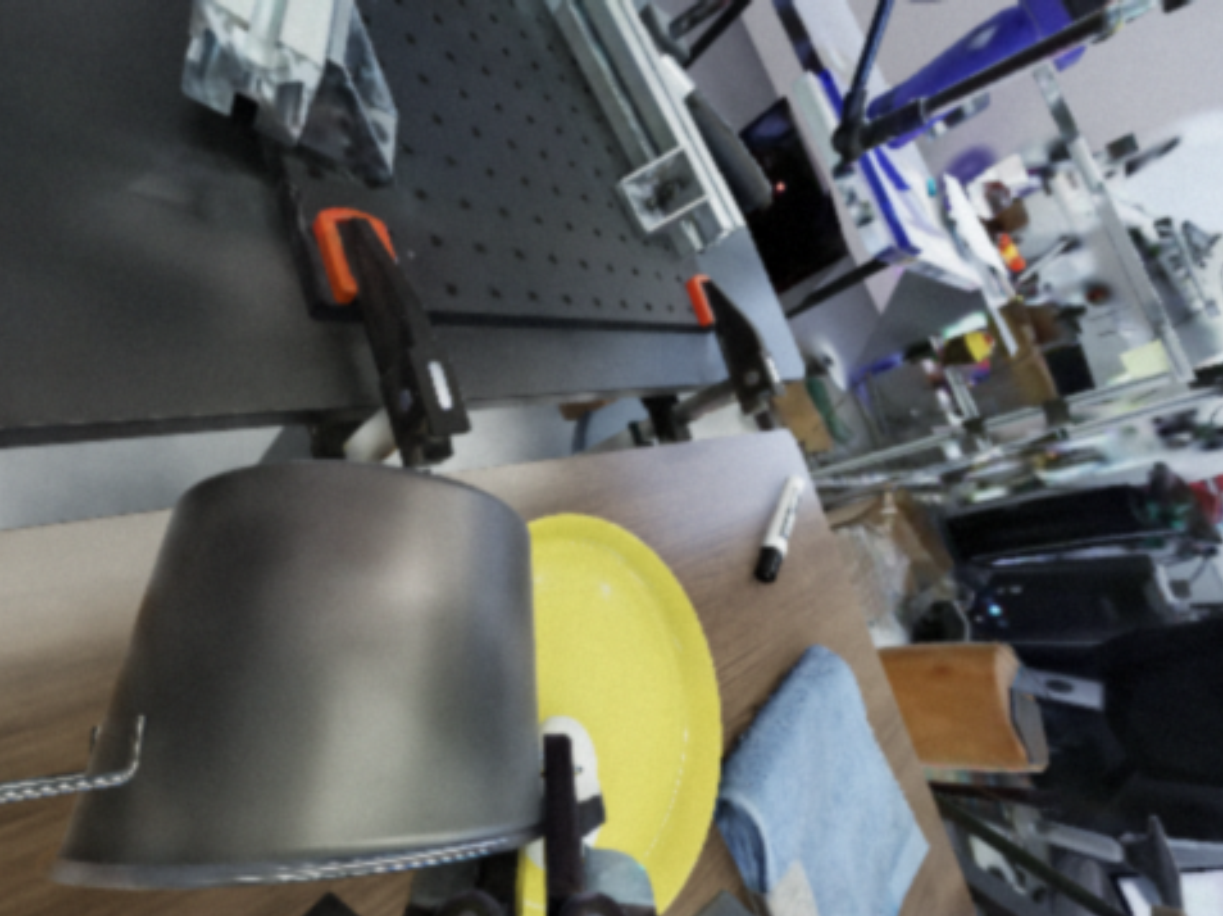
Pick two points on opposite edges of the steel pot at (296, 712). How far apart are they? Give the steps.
True size ≈ 7.1 cm
Opposite edges: (193, 485), (215, 887)
Size in pixels = √((215 - 193)² + (887 - 485)²) = 403 px
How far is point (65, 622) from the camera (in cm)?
16.7
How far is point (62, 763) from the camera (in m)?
0.16
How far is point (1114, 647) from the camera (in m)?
1.32
